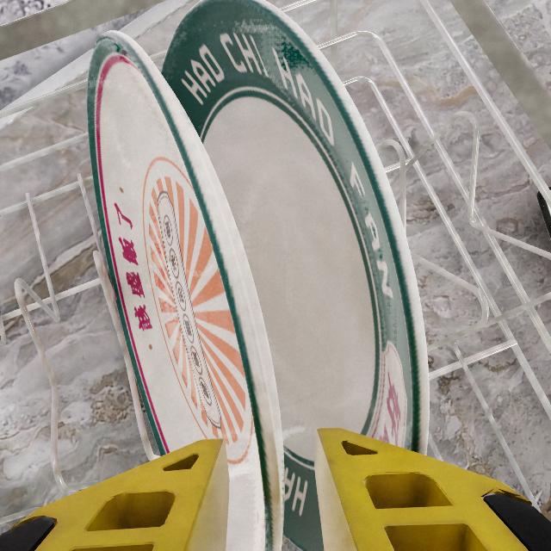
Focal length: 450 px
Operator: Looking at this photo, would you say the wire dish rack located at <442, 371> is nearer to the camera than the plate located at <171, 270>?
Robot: no
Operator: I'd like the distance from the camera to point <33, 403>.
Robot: around 25.0 cm
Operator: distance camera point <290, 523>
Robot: around 15.9 cm
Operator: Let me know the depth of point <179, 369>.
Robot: around 20.1 cm
